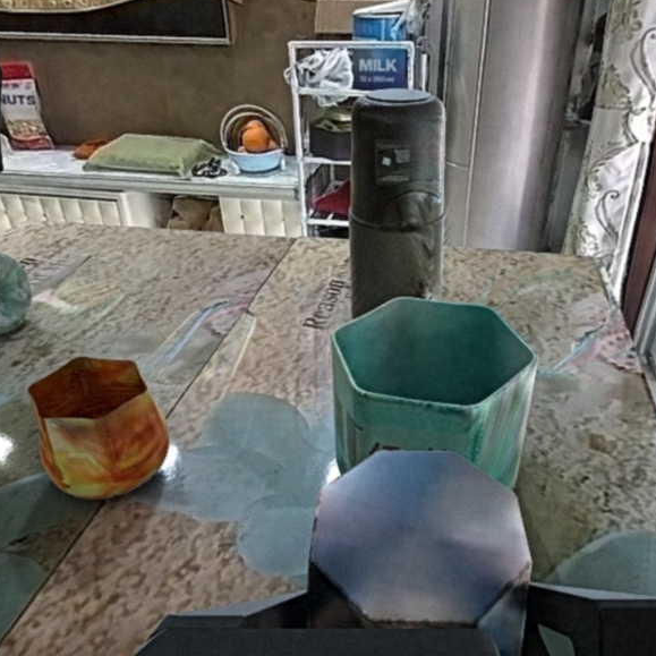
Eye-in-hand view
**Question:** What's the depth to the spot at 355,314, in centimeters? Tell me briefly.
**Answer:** I'd say 49.0 centimeters.

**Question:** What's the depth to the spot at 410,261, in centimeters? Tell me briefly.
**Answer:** I'd say 43.9 centimeters.

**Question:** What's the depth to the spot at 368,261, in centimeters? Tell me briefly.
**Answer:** I'd say 44.9 centimeters.

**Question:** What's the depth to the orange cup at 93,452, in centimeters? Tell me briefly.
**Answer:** I'd say 32.1 centimeters.

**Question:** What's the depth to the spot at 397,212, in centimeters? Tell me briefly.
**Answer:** I'd say 42.1 centimeters.

